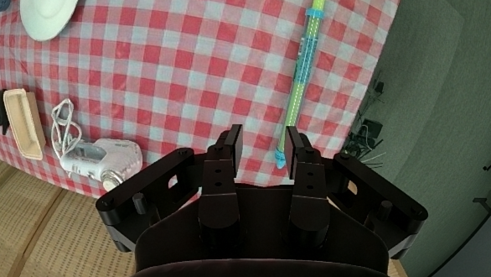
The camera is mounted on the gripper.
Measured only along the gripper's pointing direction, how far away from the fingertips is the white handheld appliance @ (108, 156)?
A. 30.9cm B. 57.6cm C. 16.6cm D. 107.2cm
C
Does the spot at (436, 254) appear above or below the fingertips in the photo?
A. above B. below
B
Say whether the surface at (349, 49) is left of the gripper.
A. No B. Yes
A
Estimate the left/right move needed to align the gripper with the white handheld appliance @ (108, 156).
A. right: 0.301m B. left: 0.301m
B
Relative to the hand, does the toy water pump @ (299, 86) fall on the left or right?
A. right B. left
A
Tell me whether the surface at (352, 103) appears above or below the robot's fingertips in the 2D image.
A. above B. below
A
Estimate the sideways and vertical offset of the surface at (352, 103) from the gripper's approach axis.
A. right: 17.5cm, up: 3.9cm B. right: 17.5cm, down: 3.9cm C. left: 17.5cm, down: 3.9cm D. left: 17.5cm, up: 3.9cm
B
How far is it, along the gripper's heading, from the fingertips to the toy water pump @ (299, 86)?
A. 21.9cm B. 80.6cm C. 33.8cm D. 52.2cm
A
